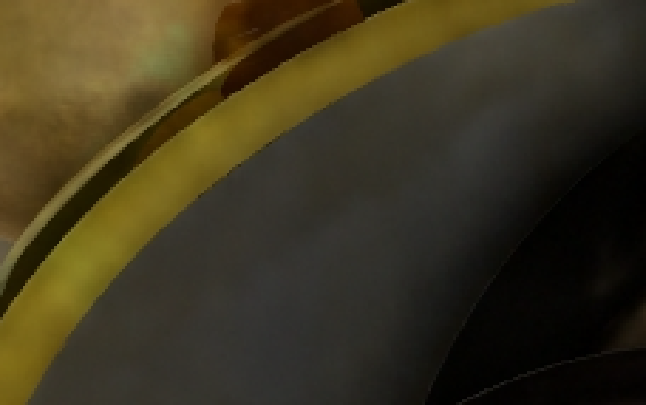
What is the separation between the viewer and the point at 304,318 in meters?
0.206

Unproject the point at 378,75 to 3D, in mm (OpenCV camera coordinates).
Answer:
(4, -9, 193)

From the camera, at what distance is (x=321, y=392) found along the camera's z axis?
212mm

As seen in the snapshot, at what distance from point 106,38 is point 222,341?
0.024m

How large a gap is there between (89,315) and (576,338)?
42 millimetres

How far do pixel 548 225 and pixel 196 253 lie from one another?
31mm

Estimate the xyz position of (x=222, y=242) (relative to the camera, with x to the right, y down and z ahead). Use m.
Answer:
(-0.007, 0.003, 0.192)

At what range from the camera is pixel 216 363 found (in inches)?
7.88

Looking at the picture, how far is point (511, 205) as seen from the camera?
211mm

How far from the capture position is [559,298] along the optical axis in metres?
0.207

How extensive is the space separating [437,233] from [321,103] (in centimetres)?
2.2

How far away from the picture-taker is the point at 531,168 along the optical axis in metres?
0.209

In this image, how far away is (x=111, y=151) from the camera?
0.610 ft

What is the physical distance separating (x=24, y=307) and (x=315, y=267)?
0.101ft

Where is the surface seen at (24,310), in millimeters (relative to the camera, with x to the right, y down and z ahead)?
(-19, 7, 178)

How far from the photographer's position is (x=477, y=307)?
210 mm

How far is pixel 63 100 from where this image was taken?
19.1 cm

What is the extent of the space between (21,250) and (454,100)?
36 millimetres
